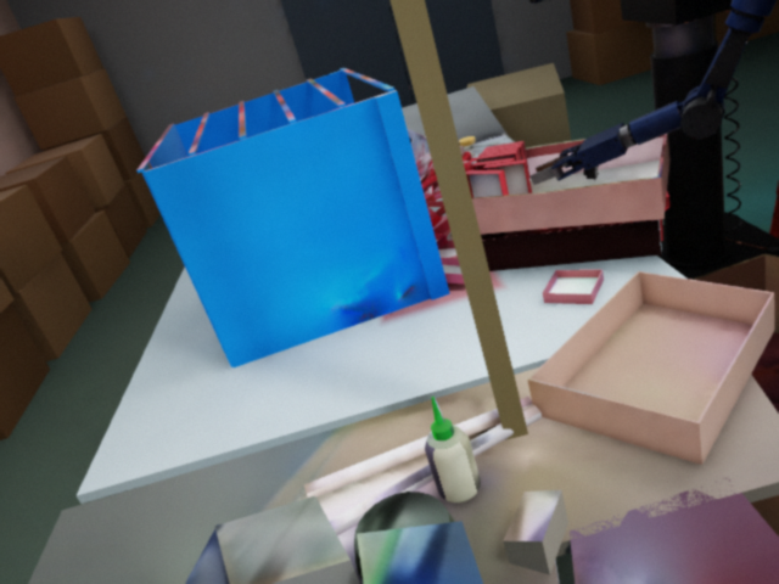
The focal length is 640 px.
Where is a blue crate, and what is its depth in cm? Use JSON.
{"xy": [272, 248], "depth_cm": 121.3}
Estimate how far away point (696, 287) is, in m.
1.004
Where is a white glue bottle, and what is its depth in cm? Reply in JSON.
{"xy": [449, 448], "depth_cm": 78.2}
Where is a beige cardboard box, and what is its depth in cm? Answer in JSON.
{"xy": [637, 391], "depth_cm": 90.6}
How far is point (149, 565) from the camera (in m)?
0.870
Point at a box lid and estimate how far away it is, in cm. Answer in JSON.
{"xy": [576, 287], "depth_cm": 120.5}
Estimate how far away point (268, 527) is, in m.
0.738
